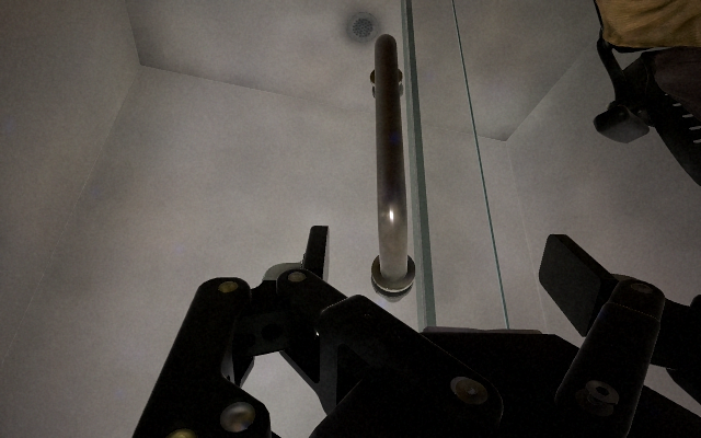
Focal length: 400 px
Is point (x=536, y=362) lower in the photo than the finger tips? Yes.
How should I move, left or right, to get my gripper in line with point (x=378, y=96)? Should be left.
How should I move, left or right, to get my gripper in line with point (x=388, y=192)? Should be left.
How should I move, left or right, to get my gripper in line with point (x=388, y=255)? Should be left.
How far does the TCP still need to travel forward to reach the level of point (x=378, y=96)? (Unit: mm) Roughly 152 millimetres.
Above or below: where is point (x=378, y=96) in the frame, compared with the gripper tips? In the frame, point (x=378, y=96) is above the gripper tips.
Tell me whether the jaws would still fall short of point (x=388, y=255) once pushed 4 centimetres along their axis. Yes.
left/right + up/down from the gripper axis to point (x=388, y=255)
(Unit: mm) It's 11 millimetres left and 45 millimetres down in the gripper's frame.
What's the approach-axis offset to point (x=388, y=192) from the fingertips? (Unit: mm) Approx. 79 millimetres.
